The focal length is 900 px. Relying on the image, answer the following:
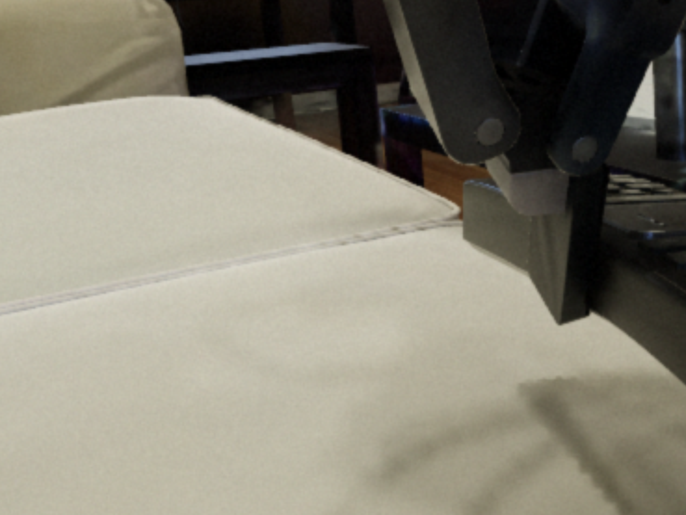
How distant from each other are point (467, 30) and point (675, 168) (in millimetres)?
849

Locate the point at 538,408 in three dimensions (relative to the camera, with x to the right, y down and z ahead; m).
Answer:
(0.060, 0.047, 0.274)

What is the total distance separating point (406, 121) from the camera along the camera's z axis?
147.2 centimetres

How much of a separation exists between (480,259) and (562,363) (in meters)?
0.171

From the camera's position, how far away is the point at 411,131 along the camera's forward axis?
4.783 feet

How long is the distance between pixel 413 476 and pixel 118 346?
18.0cm

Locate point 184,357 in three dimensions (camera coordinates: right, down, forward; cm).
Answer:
(-5.9, 3.8, 36.3)

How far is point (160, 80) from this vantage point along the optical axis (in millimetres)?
1471

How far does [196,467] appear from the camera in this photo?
279 mm

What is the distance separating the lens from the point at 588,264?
175 mm

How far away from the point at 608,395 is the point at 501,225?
0.078 meters

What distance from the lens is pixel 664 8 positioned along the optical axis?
5.37 inches

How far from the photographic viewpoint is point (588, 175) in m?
0.162

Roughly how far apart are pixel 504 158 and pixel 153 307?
30.4 centimetres

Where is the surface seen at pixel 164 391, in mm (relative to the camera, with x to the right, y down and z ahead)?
(-62, 47, 336)

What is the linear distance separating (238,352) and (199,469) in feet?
0.276

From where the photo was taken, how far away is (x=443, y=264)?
453 mm

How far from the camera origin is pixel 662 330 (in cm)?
14.6
